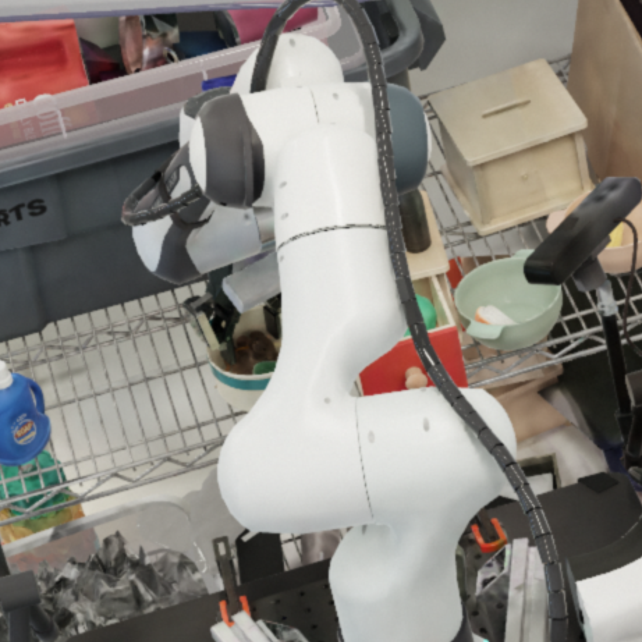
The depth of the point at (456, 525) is 2.8m.
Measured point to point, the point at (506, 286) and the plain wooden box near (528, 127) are 0.2m apart.
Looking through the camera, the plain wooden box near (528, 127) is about 3.7m away.
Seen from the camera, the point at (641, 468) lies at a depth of 3.1m.
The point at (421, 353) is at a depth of 2.7m.
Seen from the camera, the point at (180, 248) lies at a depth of 3.2m.
